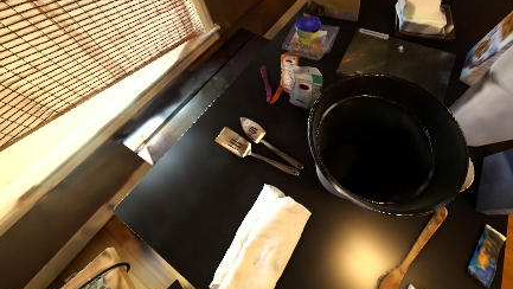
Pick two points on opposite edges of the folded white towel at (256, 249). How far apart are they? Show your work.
Actual span: about 14.2 cm
Edge pixels: (234, 238), (286, 264)
Apparent span = sqrt((286 - 234)^2 + (264 - 238)^2) = 58 px
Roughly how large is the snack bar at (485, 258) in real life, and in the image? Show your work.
Actual span: about 13.3 cm
Edge pixels: (477, 280), (497, 232)
Apparent span = sqrt((497 - 477)^2 + (280 - 232)^2) = 52 px
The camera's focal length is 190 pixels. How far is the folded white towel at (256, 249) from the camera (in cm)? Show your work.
Distance = focal length * actual span / apparent span = 190 * 14.2 / 58 = 46.5 cm
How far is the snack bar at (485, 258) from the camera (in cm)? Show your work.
Distance = focal length * actual span / apparent span = 190 * 13.3 / 52 = 48.6 cm
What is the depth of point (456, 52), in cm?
78.5
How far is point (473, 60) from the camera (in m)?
0.696
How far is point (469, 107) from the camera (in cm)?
52.3
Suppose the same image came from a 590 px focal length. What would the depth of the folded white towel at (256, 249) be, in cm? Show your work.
Distance = focal length * actual span / apparent span = 590 * 14.2 / 58 = 144.4 cm
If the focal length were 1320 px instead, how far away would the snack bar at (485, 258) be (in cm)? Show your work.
Distance = focal length * actual span / apparent span = 1320 * 13.3 / 52 = 337.6 cm
